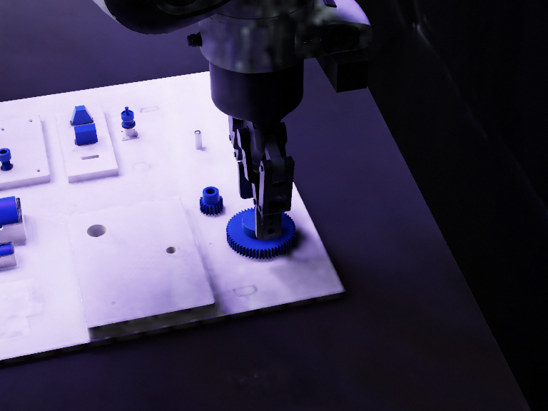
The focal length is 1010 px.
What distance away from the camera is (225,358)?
81.1 centimetres

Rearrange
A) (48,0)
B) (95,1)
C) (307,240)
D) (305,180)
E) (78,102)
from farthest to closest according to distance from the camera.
1. (48,0)
2. (78,102)
3. (305,180)
4. (307,240)
5. (95,1)

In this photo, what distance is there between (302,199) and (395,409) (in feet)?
0.88

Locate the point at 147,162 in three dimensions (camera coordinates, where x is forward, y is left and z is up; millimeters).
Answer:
(1009, 126, 43)

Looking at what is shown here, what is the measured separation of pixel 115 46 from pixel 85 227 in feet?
1.19

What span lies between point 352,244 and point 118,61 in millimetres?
413

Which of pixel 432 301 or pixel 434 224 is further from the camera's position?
pixel 434 224

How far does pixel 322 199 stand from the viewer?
972 millimetres

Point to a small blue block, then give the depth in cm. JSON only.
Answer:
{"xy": [83, 113], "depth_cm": 104.1}

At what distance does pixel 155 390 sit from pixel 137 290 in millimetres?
97

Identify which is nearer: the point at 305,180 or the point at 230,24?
the point at 230,24

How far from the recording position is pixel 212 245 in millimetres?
909

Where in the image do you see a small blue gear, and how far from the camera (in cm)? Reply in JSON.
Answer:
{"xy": [214, 203], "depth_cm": 93.8}

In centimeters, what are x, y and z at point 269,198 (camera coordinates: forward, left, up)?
(83.1, 0.4, 0.6)

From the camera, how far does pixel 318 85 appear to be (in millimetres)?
1133

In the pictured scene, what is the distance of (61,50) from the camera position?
119.8 centimetres

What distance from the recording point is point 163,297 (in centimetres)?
83.8

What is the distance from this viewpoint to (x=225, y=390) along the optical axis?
2.574ft

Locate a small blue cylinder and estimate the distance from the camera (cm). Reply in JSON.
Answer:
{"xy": [125, 118], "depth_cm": 102.6}

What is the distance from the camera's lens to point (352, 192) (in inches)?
38.61
